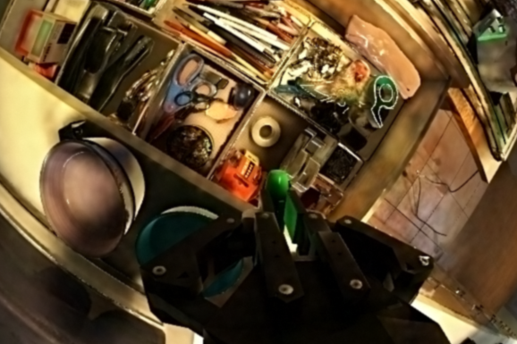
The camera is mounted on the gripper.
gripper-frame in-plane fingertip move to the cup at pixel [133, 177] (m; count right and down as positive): (-0.123, -0.003)
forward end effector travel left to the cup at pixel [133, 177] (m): 0.044
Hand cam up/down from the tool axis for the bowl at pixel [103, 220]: down
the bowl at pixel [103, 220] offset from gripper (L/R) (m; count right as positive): -0.170
